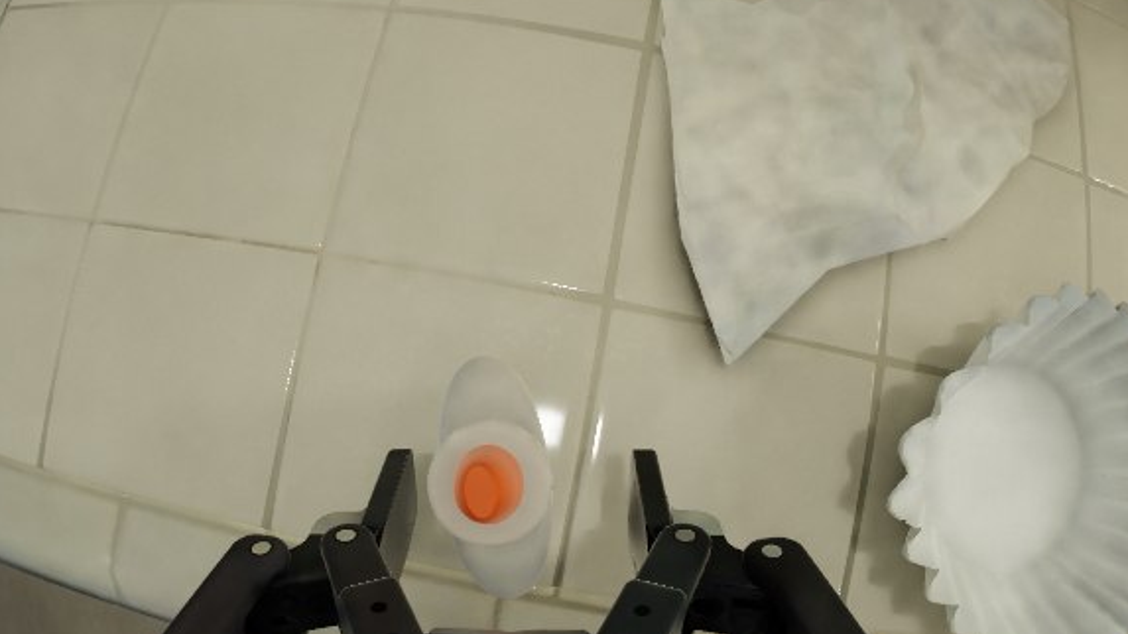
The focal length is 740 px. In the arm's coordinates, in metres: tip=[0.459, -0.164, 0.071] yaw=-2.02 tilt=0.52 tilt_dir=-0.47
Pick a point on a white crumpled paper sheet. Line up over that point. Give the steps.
White crumpled paper sheet: pixel (910, 95)
Where the gripper would land: (524, 464)
Error right in the picture: about 0.159 m
Error up in the picture: about 0.150 m
Picture right, in the arm's axes = (cos(yaw), sin(yaw)) = (cos(-2.02), sin(-2.02)) = (-0.434, -0.901)
Picture up, in the arm's axes = (-sin(yaw), cos(yaw)) = (0.901, -0.434)
Move = error right * picture right + error up * picture up = 0.159 * (-0.434, -0.901) + 0.150 * (0.901, -0.434) = (0.066, -0.208) m
Goal = tip + move = (0.459, -0.164) + (0.066, -0.208) = (0.525, -0.372) m
Length of the move = sqrt(0.066^2 + (-0.208)^2) = 0.218 m
Already lined up (within 0.02 m)? 0.218 >= 0.02, so no
